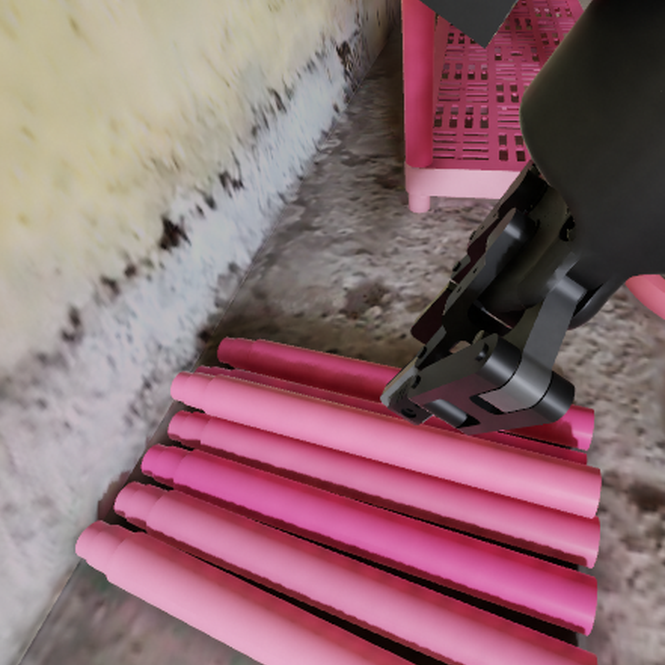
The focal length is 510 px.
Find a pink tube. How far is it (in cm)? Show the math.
Location: (388, 486)
Edge pixels: (169, 430), (598, 543)
Size in pixels = √((598 - 169)² + (543 - 430)²) = 444 px
Real size ≈ 24.3 cm
Depth = focal length × real size / size in pixels = 510 × 24.3 / 444 = 27.9 cm
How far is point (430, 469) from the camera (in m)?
0.27
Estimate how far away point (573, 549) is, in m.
0.25
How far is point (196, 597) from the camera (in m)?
0.23
